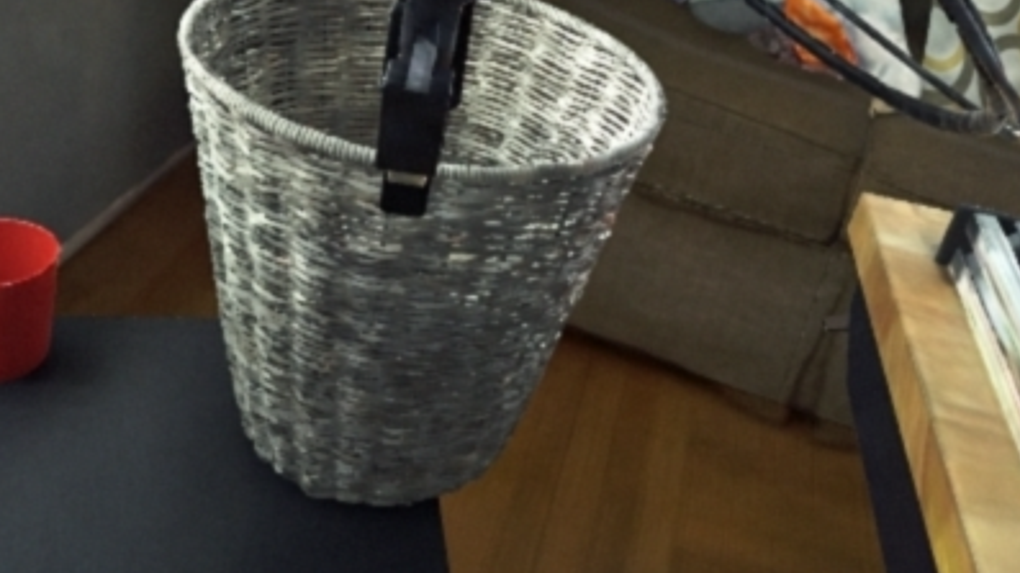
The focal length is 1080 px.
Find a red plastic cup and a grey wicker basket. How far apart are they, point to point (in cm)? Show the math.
Red plastic cup: pixel (1, 294), depth ≈ 67.0 cm
Grey wicker basket: pixel (332, 453), depth ≈ 66.1 cm
Difference across the image ≈ 22.9 cm
Depth difference = 67.0 - 66.1 = 0.9 cm
Straight-line distance = √(difference across the image² + depth difference²) = √(22.9² + 0.9²) = 22.9 cm
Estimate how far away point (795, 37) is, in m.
0.542
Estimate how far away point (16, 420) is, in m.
0.687
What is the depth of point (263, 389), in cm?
65.4
